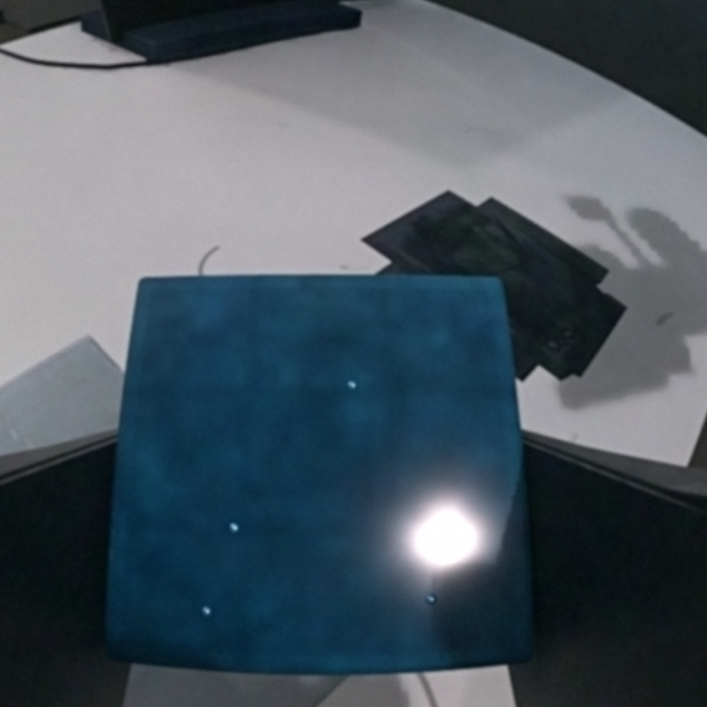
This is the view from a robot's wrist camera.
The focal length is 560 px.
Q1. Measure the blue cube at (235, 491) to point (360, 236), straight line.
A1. I get 274 millimeters.

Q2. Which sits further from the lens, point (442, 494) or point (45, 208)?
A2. Point (45, 208) is more distant.

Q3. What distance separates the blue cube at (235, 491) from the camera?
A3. 72 millimeters, roughly.

